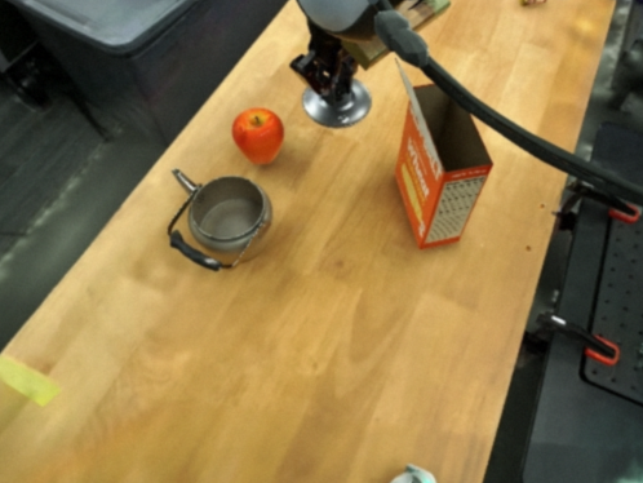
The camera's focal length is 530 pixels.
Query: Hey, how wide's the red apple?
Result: 7.9 centimetres
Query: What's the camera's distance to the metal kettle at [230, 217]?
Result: 77.6 centimetres
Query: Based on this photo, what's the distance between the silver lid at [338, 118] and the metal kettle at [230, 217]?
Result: 22.4 centimetres
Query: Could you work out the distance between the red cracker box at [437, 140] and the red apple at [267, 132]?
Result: 24.7 centimetres
